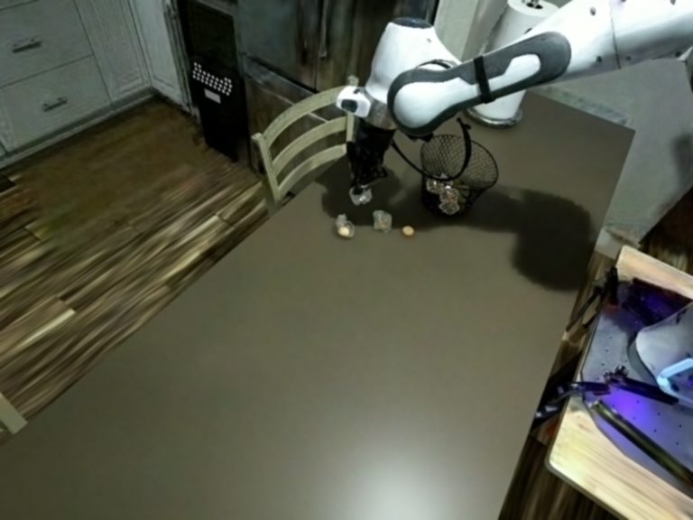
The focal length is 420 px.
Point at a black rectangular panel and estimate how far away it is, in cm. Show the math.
Location: (226, 135)
Opposite edges: (214, 64), (233, 160)
Size in pixels = sqrt((233 - 214)^2 + (160 - 64)^2) = 98 px
Physical size: about 53.5 cm
Distance = focal length * physical size / size in pixels = 420 * 53.5 / 98 = 229.3 cm
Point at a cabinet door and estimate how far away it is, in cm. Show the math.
Location: (156, 22)
Opposite edges: (95, 58), (172, 41)
Size in pixels = sqrt((172 - 95)^2 + (58 - 41)^2) = 79 px
Physical size: about 42.6 cm
Distance = focal length * physical size / size in pixels = 420 * 42.6 / 79 = 226.5 cm
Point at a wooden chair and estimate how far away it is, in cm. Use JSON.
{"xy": [276, 191], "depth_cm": 119.0}
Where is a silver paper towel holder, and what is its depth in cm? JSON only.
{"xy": [478, 120], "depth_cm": 123.3}
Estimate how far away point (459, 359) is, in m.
0.746
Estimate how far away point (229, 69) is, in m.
2.130
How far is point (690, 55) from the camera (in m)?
0.529
